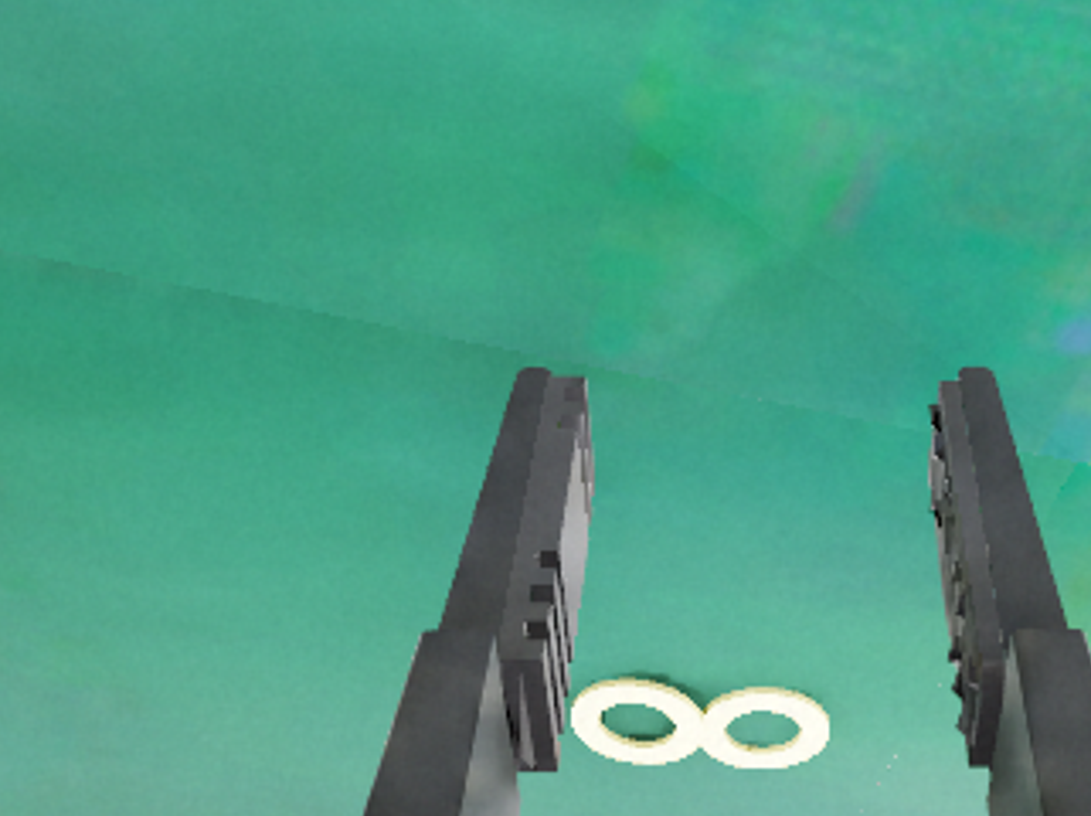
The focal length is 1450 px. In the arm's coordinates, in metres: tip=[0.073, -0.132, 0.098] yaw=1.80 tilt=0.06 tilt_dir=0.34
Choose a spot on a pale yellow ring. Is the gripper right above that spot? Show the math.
Pale yellow ring: pixel (688, 736)
Going straight down, the gripper lands at: (754, 221)
Error right in the image ~ -0.012 m
Error up in the image ~ -0.115 m
Image right, in the arm's axes = (cos(yaw), sin(yaw)) = (cos(1.80), sin(1.80)) = (-0.227, 0.974)
Image up, in the arm's axes = (-sin(yaw), cos(yaw)) = (-0.974, -0.227)
Move = error right * image right + error up * image up = -0.012 * (-0.227, 0.974) + (-0.115) * (-0.974, -0.227) = (0.115, 0.014) m
Target = tip + move = (0.073, -0.132) + (0.115, 0.014) = (0.188, -0.118) m
Length of the move = sqrt(0.115**2 + 0.014**2) = 0.116 m
Lined up (within 0.02 m)? 0.116 >= 0.02, so no
